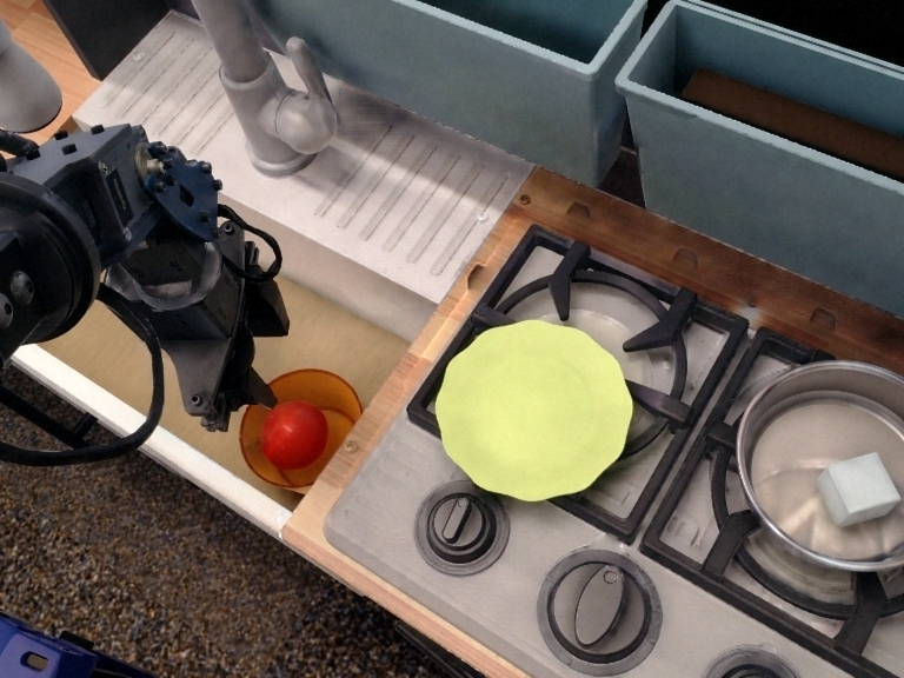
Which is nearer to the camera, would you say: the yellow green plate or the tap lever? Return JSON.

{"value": "yellow green plate"}

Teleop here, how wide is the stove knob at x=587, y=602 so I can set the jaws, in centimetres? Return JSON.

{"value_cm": 4.7}

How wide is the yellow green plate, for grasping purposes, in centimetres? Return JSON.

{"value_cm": 9.7}

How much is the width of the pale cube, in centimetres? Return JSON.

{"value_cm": 3.1}

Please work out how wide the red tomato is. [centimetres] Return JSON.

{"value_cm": 4.3}

